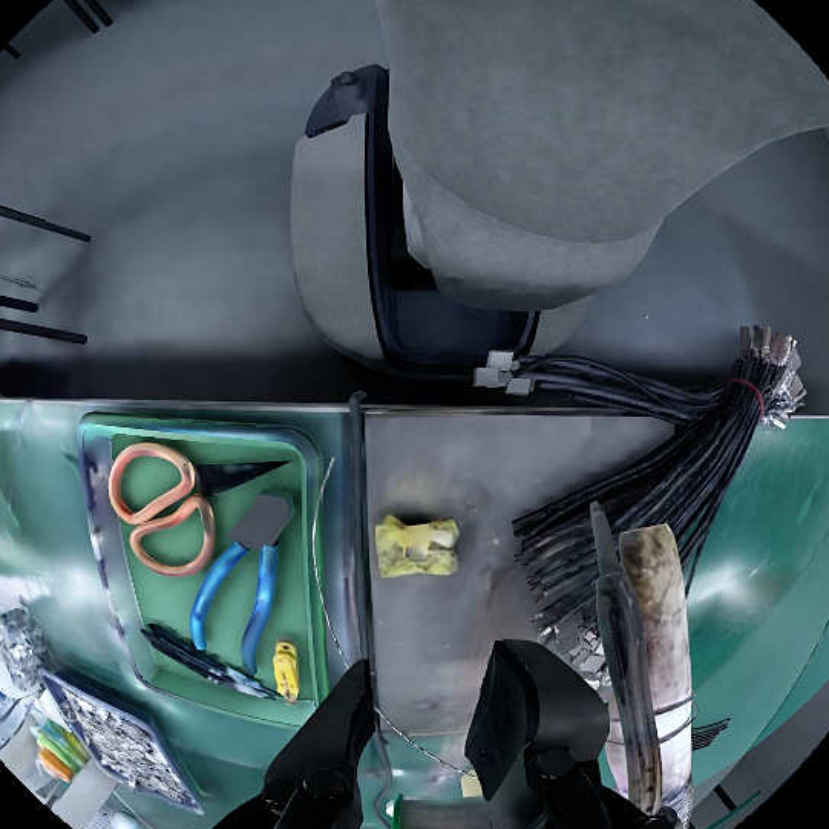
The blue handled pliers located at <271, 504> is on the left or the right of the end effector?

Left

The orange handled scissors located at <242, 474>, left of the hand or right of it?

Left

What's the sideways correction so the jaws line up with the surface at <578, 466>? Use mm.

Right by 95 millimeters

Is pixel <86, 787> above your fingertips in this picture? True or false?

False

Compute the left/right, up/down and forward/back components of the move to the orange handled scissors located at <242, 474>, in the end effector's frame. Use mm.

Left by 93 millimeters; up by 27 millimeters; forward by 95 millimeters

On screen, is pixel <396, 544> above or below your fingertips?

Above

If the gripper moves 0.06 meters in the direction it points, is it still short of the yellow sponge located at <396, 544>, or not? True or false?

True

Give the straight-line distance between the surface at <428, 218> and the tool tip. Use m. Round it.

0.24 meters

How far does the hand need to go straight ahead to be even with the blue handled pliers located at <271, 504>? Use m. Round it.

0.09 meters

